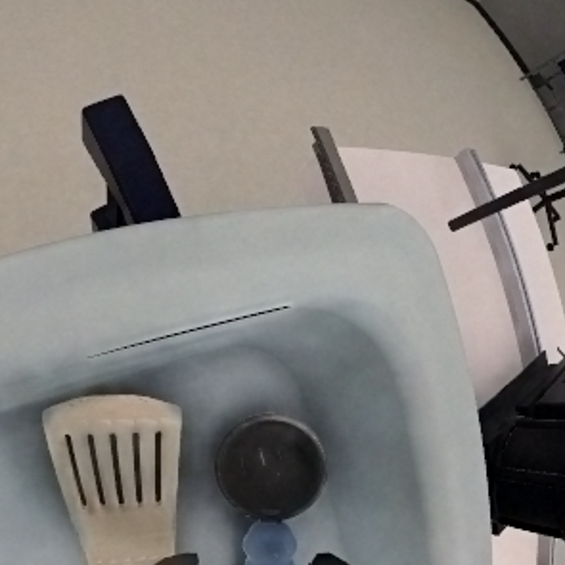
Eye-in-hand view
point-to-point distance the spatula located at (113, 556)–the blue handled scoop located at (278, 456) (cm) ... 7.2
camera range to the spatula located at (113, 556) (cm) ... 8.8
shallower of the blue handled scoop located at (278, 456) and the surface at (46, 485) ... surface at (46, 485)
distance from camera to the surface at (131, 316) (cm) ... 6.2
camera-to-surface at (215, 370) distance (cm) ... 12.6
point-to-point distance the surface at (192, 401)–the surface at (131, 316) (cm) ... 6.8
